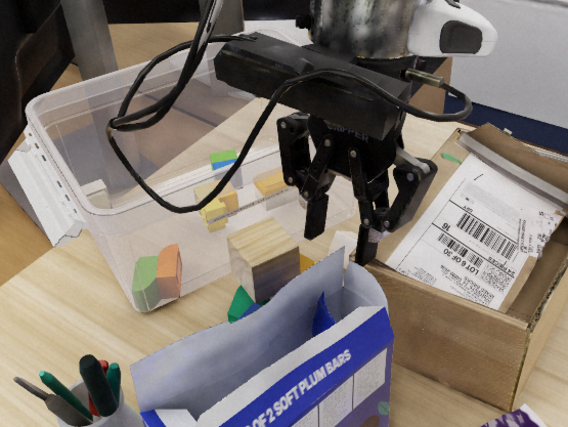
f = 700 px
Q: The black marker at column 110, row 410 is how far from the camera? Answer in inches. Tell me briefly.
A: Around 19.2 in.
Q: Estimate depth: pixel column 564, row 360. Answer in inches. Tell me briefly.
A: About 25.0 in from the camera.
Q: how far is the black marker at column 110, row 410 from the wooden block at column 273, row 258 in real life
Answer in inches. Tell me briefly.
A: ~8.3 in
